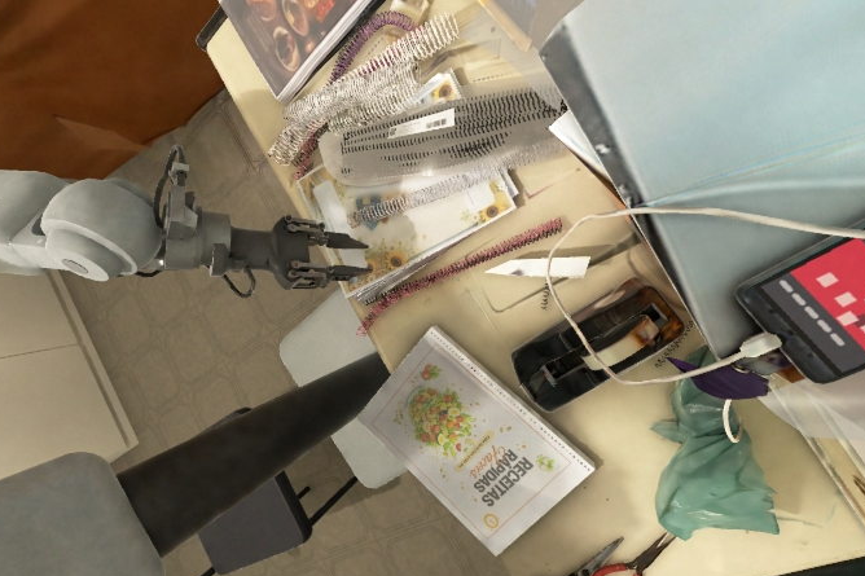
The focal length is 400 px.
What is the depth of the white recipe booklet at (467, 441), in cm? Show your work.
Actual size ≈ 29.6 cm
Endpoints: (391, 375), (547, 511)
Size in pixels = sqrt((547 - 391)^2 + (511 - 375)^2) = 207 px
Depth = focal length * actual size / size in pixels = 400 * 29.6 / 207 = 57.2 cm
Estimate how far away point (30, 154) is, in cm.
159.3
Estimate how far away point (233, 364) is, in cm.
178.2
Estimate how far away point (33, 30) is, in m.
1.175
